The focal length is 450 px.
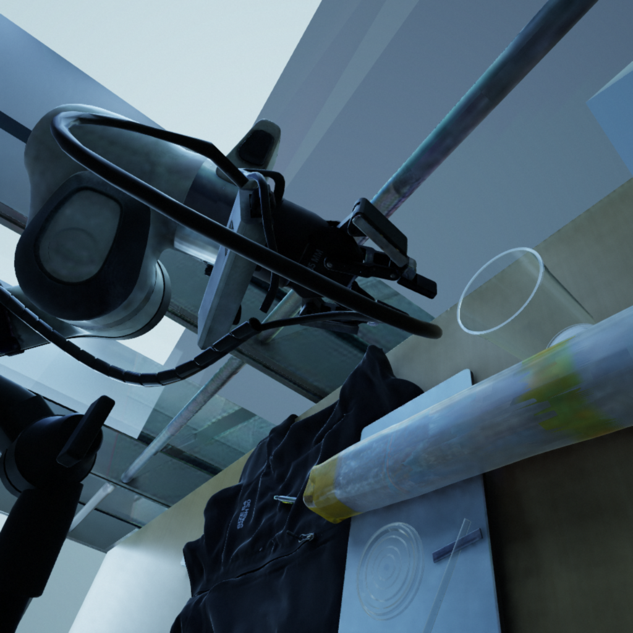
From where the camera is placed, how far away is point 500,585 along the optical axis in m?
0.38

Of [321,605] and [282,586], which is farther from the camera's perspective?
[282,586]

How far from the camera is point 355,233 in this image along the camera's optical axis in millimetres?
373

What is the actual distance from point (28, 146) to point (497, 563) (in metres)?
0.52

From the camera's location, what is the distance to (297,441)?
2.641 ft

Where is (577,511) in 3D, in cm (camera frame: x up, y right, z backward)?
(-15.6, 20.9, -35.9)

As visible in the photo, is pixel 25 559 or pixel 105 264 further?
pixel 105 264

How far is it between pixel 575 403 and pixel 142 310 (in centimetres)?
35.8

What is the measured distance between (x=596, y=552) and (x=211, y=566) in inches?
28.66

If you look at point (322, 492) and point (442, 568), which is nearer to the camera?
point (442, 568)

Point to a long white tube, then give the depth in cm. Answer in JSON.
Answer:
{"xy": [371, 472], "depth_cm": 48.9}

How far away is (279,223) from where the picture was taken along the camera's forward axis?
0.37 metres

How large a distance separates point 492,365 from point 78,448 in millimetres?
467

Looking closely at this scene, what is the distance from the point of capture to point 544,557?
36.2cm

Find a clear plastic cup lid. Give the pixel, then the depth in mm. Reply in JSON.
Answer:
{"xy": [390, 546], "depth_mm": 478}

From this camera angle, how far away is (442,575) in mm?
413

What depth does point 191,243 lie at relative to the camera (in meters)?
0.37

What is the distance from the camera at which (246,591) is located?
722mm

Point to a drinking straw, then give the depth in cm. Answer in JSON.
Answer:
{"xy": [460, 536], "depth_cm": 41.4}

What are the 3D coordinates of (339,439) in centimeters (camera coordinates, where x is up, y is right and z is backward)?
(-19.3, 3.6, -70.0)
